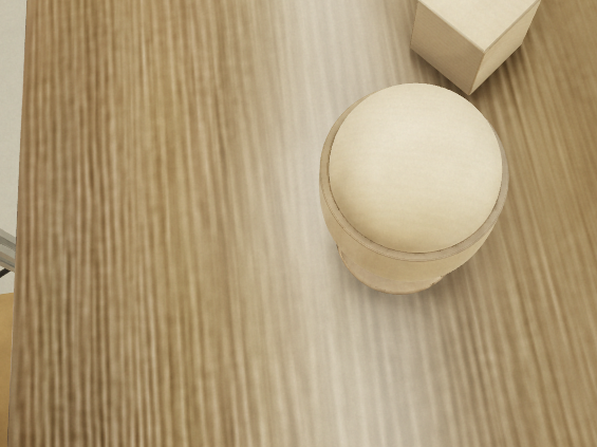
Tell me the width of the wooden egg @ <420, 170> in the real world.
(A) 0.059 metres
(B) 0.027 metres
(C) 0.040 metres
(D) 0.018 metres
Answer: C
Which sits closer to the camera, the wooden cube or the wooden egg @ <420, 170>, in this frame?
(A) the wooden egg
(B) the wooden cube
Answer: A
